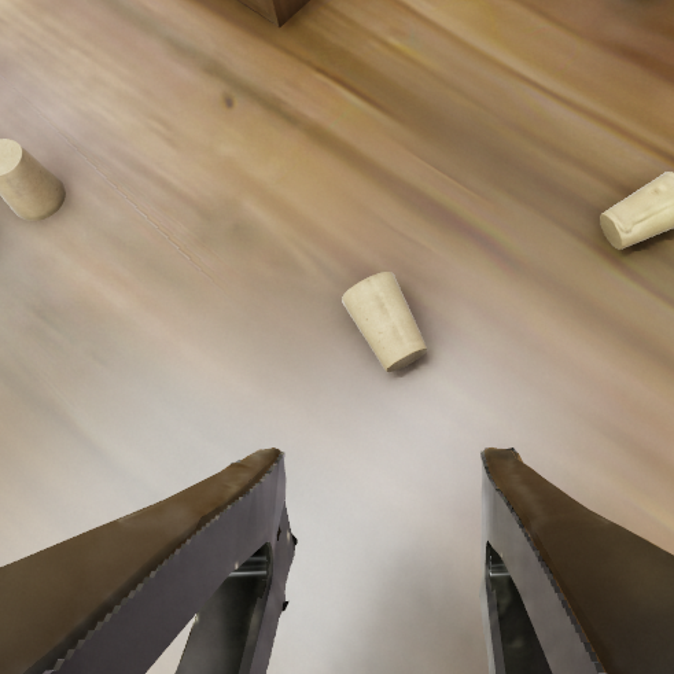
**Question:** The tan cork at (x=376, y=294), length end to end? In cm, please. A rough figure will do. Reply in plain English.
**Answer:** 3 cm, roughly.

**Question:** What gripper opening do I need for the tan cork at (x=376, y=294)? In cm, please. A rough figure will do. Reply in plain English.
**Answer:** Close to 2 cm.

